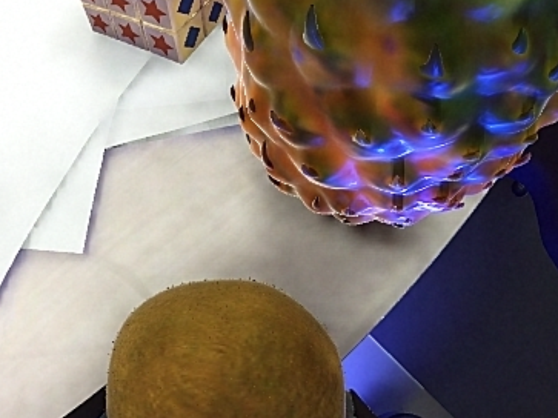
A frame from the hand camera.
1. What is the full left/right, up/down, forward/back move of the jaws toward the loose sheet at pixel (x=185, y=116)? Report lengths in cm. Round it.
left by 2; up by 6; forward by 8
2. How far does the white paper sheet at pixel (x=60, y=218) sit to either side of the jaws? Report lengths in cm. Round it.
left by 7
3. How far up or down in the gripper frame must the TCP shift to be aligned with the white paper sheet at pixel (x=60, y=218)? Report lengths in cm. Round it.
up by 3
